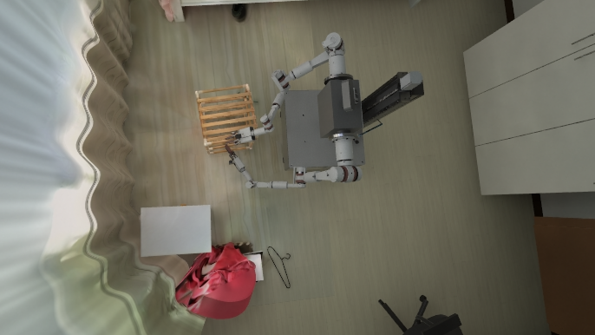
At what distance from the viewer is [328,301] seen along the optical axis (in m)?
2.696

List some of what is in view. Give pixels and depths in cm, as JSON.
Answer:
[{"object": "red blanket", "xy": [217, 292], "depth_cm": 219.6}, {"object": "wooden slatted shelf rack", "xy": [204, 126], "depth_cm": 206.4}]

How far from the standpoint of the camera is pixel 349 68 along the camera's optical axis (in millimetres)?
2943

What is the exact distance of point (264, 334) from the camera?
2571mm

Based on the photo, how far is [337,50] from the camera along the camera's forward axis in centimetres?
191.7

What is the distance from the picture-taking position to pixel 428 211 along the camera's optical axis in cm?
295.1

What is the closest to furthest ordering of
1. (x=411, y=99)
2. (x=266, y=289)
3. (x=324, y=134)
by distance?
(x=411, y=99), (x=324, y=134), (x=266, y=289)

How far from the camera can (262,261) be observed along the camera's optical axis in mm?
2625

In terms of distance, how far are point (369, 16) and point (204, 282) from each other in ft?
8.458

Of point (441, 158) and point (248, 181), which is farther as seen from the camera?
point (441, 158)

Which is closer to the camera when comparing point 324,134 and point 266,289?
point 324,134

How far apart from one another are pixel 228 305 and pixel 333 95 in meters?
1.482

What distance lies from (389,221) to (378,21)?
1768 millimetres

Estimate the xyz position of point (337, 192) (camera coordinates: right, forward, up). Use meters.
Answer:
(0.332, 2.806, -0.204)

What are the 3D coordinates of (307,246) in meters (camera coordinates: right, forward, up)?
(0.079, 2.708, -0.627)

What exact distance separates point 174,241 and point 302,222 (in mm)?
1022

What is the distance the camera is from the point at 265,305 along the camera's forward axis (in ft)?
8.519

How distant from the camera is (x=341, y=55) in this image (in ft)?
6.280
